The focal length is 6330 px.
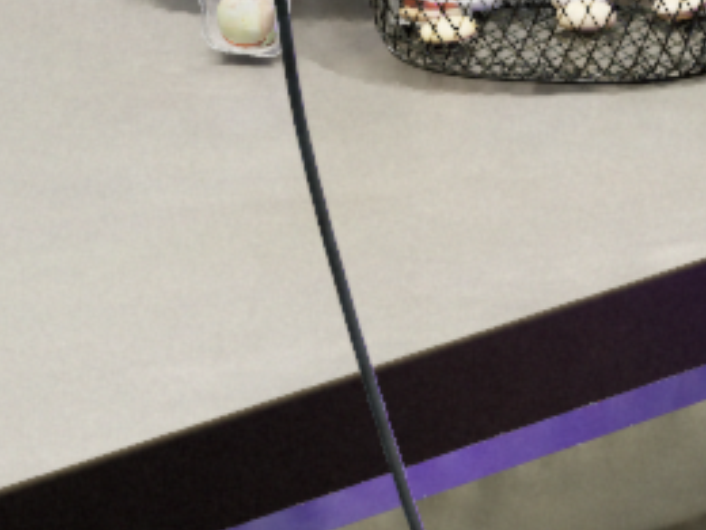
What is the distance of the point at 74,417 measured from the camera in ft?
7.064

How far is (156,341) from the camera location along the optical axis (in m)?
2.228

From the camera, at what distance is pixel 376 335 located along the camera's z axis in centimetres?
222.9

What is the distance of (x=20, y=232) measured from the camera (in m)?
2.349

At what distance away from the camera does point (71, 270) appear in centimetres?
230.5

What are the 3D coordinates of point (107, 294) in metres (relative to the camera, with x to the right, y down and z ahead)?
(-0.088, 0.011, 2.278)

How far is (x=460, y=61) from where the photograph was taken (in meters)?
2.540

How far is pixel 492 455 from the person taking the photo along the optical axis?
8.011 ft

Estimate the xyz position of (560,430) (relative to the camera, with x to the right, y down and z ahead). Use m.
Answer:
(0.081, 0.065, 2.466)

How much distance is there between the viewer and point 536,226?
234.5 cm
